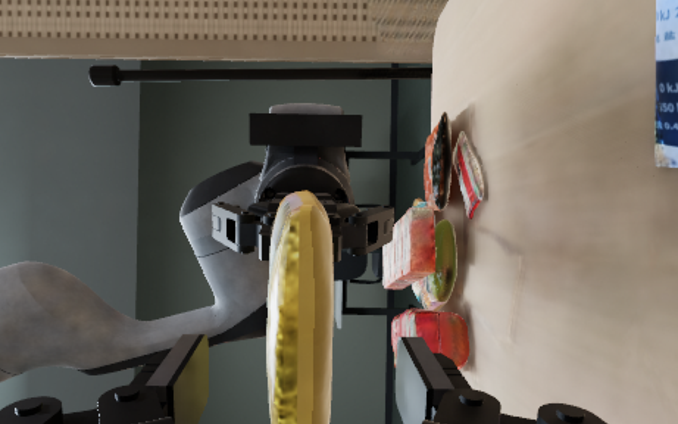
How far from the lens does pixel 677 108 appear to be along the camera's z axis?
0.269 metres

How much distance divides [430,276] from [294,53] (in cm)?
53.8

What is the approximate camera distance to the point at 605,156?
354 millimetres

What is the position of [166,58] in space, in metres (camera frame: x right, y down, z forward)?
(-0.336, -0.298, 0.973)

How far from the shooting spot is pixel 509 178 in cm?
52.1

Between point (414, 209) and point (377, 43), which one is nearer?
point (414, 209)

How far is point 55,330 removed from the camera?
0.462 m

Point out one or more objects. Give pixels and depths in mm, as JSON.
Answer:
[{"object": "black rod", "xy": [97, 74], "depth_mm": 895}, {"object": "yellow biscuit packet", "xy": [309, 421], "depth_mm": 156}]

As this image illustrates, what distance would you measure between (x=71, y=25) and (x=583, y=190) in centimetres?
97.6

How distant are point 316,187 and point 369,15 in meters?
0.709

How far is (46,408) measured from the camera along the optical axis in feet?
0.319

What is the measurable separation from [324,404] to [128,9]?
1013 millimetres

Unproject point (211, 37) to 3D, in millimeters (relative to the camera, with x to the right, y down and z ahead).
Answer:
(-250, -337, 980)

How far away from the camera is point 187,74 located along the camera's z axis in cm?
91.0

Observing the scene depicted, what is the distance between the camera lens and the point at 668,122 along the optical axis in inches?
10.97

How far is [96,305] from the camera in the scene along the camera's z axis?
504 millimetres

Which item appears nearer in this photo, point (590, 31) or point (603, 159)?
point (603, 159)

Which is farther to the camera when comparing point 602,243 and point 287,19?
point 287,19
